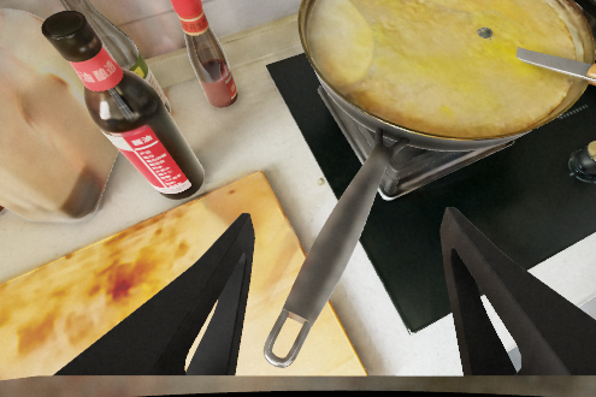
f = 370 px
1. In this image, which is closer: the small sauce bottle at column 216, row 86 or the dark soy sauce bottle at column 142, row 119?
the dark soy sauce bottle
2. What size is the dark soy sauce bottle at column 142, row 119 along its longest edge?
approximately 24.0 cm
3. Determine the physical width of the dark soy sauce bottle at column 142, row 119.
approximately 6.2 cm
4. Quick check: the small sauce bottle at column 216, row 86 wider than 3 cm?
yes
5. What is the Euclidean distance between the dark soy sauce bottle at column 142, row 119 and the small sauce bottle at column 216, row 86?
approximately 18.2 cm
